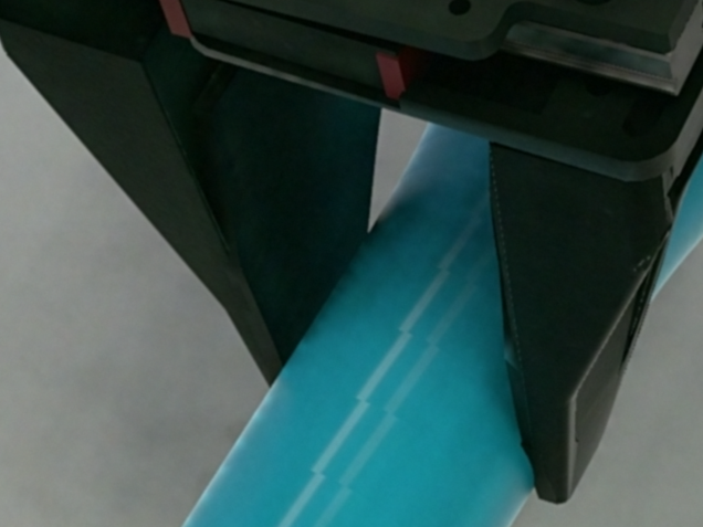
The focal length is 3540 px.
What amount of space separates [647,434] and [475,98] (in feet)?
0.558

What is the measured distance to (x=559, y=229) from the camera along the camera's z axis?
0.399 meters

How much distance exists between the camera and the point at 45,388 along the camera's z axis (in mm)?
567

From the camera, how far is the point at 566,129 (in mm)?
384

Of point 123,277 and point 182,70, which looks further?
point 123,277

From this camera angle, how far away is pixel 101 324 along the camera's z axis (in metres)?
0.576

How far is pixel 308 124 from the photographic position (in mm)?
446

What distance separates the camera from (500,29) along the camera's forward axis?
0.379 metres

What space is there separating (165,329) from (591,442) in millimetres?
135

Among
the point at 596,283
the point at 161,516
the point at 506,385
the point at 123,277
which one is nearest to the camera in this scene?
the point at 596,283

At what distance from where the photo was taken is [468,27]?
37.8 cm

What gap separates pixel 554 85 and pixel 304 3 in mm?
29

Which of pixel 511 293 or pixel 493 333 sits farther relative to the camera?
pixel 493 333

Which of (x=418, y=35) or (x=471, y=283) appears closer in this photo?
(x=418, y=35)

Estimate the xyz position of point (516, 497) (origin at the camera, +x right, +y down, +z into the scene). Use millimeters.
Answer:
(21, 30, 447)

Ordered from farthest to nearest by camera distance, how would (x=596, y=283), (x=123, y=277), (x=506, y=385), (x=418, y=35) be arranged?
(x=123, y=277)
(x=506, y=385)
(x=596, y=283)
(x=418, y=35)

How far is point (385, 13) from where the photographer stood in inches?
15.02

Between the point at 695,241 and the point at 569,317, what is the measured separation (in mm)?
72

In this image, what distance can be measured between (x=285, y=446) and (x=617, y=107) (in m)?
0.073

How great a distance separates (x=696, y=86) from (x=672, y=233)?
0.291 feet

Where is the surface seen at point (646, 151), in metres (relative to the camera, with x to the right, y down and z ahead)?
(0.032, -0.012, 0.380)

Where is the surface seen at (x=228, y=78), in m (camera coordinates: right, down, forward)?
(-0.015, -0.022, 0.426)

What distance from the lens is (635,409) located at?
1.815 feet
